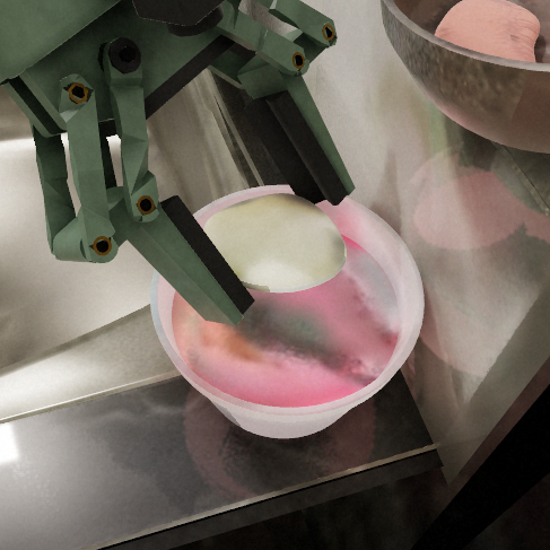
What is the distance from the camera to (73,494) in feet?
0.980

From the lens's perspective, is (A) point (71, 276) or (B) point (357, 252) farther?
(A) point (71, 276)

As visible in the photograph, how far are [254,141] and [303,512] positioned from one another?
78.4 centimetres

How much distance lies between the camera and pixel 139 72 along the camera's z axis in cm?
20.2

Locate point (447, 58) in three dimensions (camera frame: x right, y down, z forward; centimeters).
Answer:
(4.1, -5.2, 16.0)

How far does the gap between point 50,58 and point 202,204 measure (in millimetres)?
307

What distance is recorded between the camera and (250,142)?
1.413 feet

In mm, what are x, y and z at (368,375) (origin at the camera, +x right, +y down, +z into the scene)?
(40, 43, 279)

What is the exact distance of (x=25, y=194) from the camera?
650 mm

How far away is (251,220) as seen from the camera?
261mm

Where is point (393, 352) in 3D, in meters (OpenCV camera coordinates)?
(0.051, 0.033, 0.282)

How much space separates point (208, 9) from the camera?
18.0 cm

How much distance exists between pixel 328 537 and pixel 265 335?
679 mm

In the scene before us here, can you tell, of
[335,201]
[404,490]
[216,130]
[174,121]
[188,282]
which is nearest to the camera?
[188,282]

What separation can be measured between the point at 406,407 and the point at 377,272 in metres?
0.071

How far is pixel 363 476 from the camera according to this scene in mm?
307

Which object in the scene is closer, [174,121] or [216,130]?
[216,130]

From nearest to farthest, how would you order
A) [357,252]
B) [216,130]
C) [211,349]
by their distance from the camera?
[211,349], [357,252], [216,130]

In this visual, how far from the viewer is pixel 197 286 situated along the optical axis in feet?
0.741

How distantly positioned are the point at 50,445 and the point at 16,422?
0.022 m

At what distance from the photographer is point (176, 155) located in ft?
2.006

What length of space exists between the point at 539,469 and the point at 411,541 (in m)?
0.146

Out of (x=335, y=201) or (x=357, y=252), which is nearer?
(x=335, y=201)
